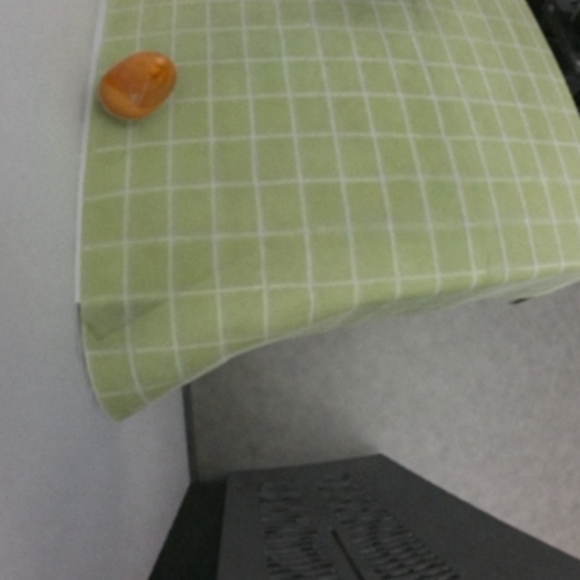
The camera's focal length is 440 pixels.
the depth at the surface at x=371, y=279?
It's 37.9 cm away.
the depth at the surface at x=448, y=455?
It's 110.7 cm away.
the depth at the surface at x=183, y=537?
It's 61.1 cm away.
the depth at the surface at x=173, y=444?
It's 79.3 cm away.
the depth at the surface at x=29, y=102?
It's 25.2 cm away.
